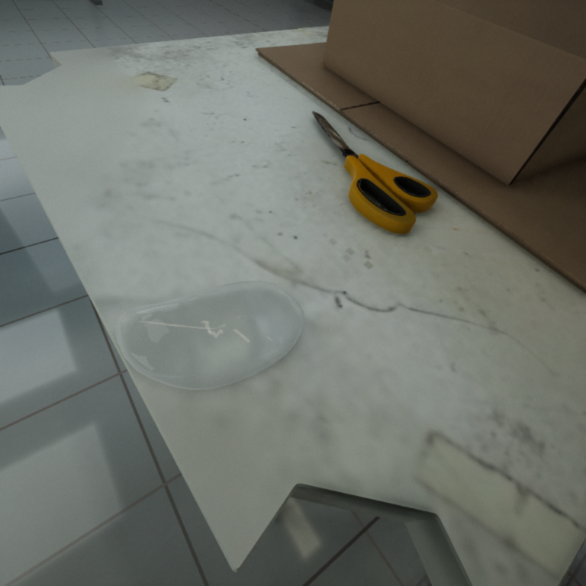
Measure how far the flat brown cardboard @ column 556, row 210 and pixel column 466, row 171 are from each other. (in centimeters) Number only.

9.4

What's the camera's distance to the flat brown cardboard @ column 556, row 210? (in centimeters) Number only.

33.3

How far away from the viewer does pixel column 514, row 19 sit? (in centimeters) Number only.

29.7

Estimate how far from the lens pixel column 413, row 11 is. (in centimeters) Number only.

36.7

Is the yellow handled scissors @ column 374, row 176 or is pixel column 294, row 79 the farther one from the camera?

pixel column 294, row 79

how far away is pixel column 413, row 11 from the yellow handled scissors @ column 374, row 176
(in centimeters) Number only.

20.2

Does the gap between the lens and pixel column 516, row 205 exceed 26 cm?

Yes

